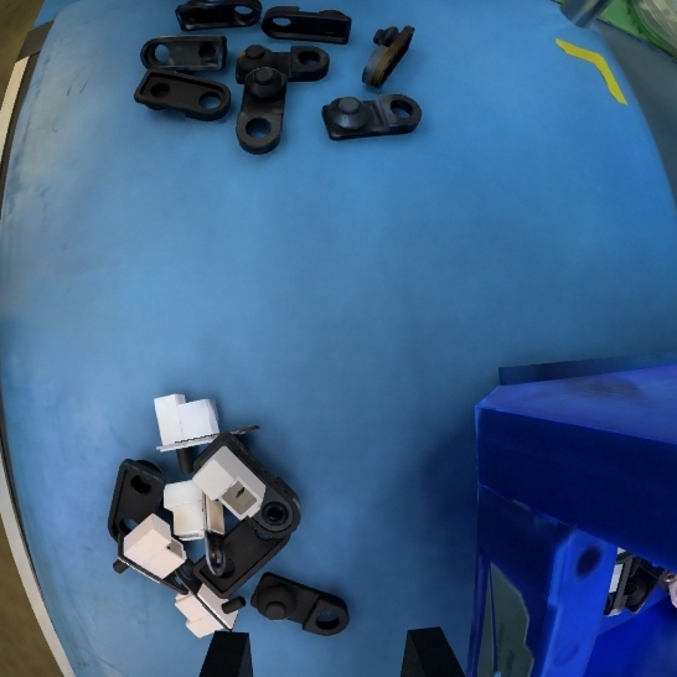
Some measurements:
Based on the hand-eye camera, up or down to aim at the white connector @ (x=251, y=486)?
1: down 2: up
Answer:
2
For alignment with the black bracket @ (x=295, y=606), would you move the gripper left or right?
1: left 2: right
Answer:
1
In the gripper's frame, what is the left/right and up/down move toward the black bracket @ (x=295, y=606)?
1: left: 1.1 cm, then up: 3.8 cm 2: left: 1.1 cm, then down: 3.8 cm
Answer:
2
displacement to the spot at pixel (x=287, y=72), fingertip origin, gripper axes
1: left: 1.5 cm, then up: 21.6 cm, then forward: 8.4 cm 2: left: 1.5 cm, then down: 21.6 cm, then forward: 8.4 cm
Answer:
1
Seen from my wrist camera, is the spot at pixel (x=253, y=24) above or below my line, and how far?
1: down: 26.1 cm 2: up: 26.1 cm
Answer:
2
